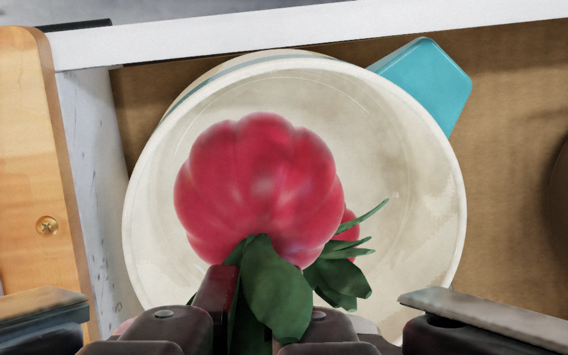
Question: Using depth, how far is the red radish at column 246, row 180 from the spot at pixel column 56, row 334?
Answer: It comes to 63 millimeters.

Question: How far would I have to move to get from the spot at pixel column 297, row 162 to the spot at pixel column 88, row 89 in a straight line?
Answer: approx 121 millimeters

Question: Distance of the spot at pixel column 423, row 272 relative to the spot at pixel column 567, row 354?
Answer: Somewhere around 191 millimeters.

Question: Find which of the spot at pixel column 88, row 89 and the red radish at column 246, row 180 lies farther from the camera.
Answer: The spot at pixel column 88, row 89 is the farther one.

Question: When you look at this photo, can you tell me which of the two, the spot at pixel column 423, row 272 or the spot at pixel column 297, row 162, is positioned farther away from the camera that took it?
Answer: The spot at pixel column 423, row 272 is the farther one.

